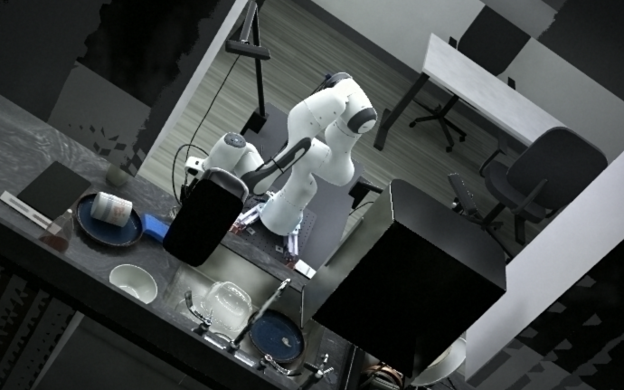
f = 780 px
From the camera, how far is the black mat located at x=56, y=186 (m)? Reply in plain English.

In this image, the depth of the black mat located at x=56, y=186 is roughly 2.39 m.

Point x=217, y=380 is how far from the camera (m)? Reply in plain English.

From where the picture was taken, point x=217, y=380 is about 2.19 m away.

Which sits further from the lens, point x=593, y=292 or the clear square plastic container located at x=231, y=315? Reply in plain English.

Comparing the clear square plastic container located at x=231, y=315 with point x=593, y=292, the object at greater depth is the clear square plastic container located at x=231, y=315.

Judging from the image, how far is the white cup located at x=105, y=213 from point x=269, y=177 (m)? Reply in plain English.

The distance separating the white cup located at x=105, y=213 and point x=269, y=177 is roughly 0.51 m.

